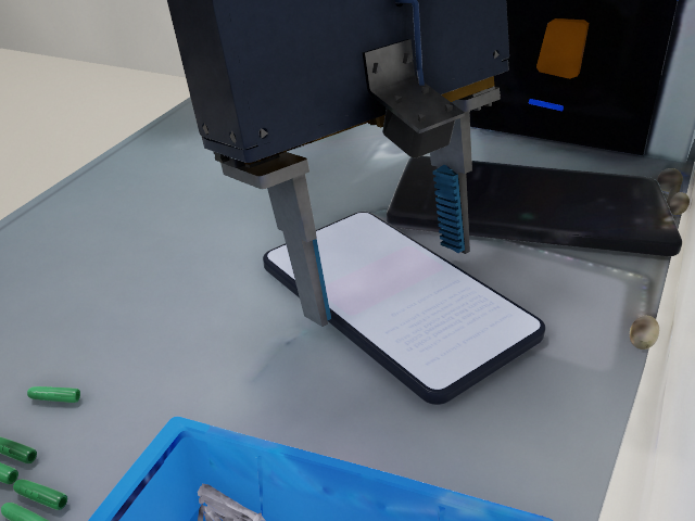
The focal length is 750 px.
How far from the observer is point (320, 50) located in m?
0.321

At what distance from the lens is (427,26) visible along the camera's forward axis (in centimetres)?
35.2

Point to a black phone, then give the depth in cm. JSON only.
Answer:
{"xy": [542, 219], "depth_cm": 46.2}

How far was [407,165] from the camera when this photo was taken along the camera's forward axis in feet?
1.713

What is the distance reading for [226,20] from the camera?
29.2cm

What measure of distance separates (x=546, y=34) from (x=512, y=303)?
225 mm

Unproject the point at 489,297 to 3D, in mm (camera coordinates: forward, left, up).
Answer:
(403, -76, -20)

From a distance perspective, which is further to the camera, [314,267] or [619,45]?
[619,45]

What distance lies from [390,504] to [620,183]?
1.031 ft

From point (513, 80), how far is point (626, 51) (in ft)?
0.267

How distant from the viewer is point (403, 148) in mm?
339

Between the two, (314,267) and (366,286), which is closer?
(314,267)

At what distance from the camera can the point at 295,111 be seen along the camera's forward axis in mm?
322

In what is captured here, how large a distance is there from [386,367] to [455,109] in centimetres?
12.8

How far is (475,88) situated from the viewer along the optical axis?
1.269ft

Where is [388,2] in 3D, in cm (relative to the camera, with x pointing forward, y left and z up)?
(33.5, -1.8, 11.5)

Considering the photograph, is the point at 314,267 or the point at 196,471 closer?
the point at 196,471

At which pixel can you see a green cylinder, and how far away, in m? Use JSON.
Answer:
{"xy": [27, 457], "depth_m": 0.326}

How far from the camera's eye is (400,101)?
1.099 feet
